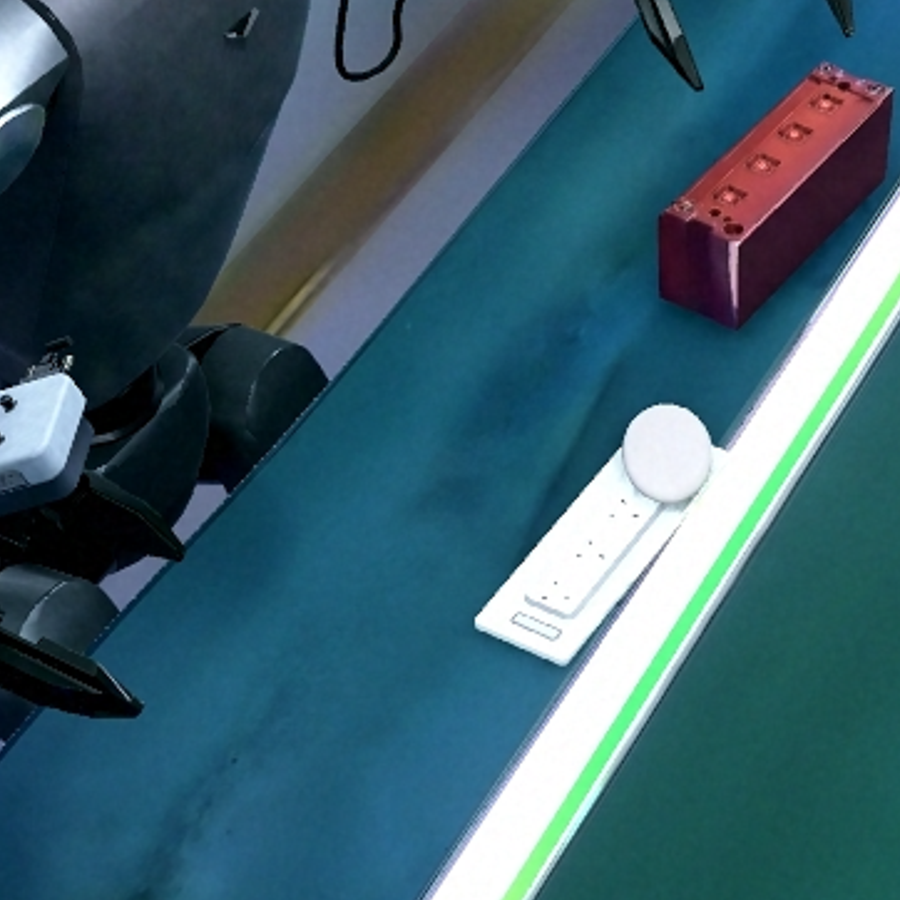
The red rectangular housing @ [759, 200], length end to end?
0.6 ft
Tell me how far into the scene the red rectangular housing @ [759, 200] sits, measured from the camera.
5.2 ft
